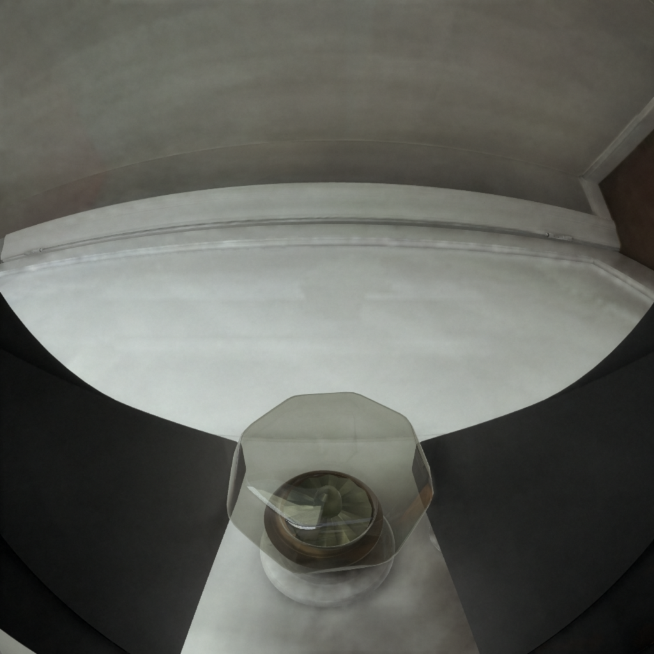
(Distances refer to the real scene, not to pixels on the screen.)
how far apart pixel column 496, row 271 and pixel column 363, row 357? Approx. 334 mm.
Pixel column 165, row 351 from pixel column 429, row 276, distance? Approx. 338 mm.
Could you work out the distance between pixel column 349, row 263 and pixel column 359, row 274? Approx. 52 mm.
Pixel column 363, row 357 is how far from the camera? Approx. 249 mm.
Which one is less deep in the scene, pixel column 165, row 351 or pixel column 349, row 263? Pixel column 165, row 351.
